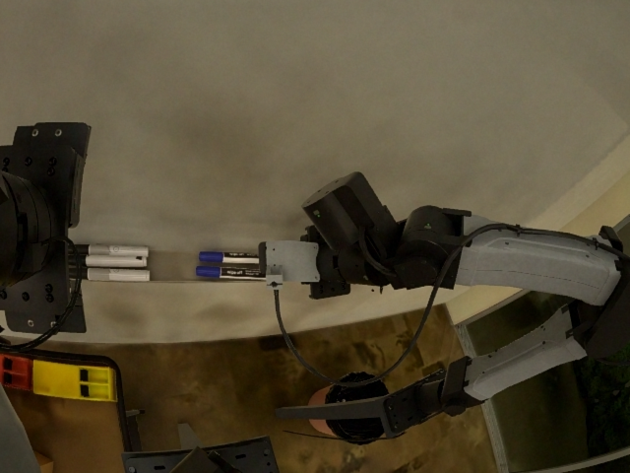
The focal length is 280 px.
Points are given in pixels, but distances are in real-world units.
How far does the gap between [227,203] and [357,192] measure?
0.611ft

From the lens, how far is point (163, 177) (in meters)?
0.289

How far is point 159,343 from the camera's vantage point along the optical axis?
0.976 metres

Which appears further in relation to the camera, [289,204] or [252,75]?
[289,204]

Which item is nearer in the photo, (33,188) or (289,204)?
(33,188)

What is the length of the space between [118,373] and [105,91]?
39.5 cm

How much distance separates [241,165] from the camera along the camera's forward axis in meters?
0.311

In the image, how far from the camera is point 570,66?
246mm

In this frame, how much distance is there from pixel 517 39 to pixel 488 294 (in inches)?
72.90

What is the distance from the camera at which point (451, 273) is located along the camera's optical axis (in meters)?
0.242

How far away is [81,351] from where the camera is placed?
776 mm

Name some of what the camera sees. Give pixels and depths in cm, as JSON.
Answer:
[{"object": "yellow slotted block", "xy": [105, 383], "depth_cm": 27.7}, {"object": "black marker", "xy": [130, 249], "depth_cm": 36.7}, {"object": "blue marker", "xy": [241, 275], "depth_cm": 44.3}]

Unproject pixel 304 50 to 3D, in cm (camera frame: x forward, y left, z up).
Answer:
(21.0, 0.9, 16.3)

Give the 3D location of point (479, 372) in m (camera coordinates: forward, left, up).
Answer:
(0.333, -0.245, -0.203)

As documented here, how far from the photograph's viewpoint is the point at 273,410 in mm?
1037

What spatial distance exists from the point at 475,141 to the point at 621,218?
1.538 metres

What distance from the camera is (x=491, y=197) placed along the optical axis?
0.559 meters

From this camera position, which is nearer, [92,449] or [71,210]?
[71,210]
